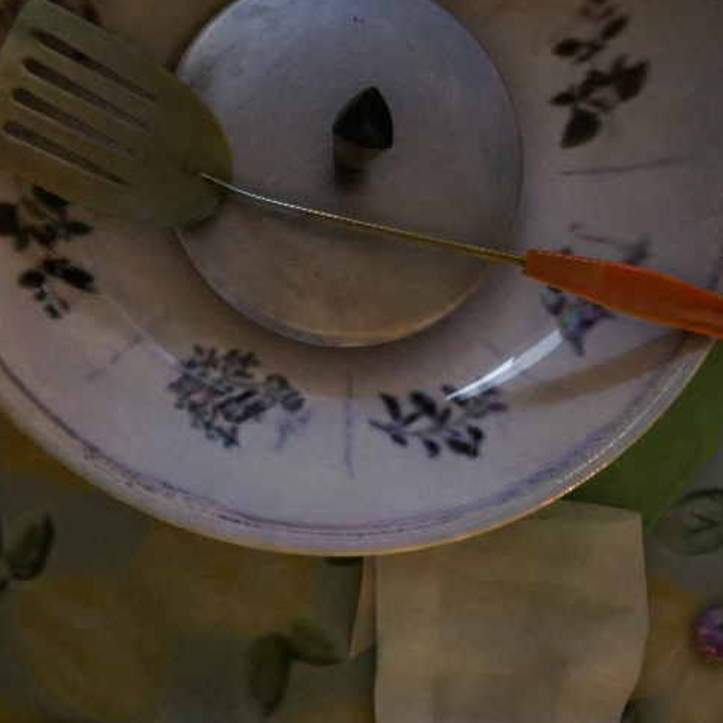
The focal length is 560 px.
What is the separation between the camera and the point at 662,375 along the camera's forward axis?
0.230m

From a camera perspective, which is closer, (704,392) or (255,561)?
(255,561)

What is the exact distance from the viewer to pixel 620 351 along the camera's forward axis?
247 mm

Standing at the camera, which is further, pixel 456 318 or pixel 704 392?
pixel 704 392

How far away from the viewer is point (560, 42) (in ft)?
0.910

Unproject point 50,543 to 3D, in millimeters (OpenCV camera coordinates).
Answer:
(-144, 85, 247)

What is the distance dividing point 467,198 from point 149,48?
0.153 meters

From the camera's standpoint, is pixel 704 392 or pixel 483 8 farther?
pixel 704 392

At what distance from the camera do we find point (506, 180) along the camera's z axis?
255mm

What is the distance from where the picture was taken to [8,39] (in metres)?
0.205

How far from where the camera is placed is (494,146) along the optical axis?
25.4 centimetres

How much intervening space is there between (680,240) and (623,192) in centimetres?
3.5

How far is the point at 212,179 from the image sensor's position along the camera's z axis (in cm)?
22.7

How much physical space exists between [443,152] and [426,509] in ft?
0.487

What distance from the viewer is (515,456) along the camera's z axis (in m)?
0.233

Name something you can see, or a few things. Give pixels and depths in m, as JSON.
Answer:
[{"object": "small purple ball", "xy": [719, 639], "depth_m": 0.300}, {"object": "slotted utensil", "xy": [195, 143], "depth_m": 0.227}, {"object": "white paper", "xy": [483, 666], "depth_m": 0.278}]

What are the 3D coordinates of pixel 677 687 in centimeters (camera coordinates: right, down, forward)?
(16.9, 17.5, 30.3)

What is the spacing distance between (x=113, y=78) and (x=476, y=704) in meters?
0.341
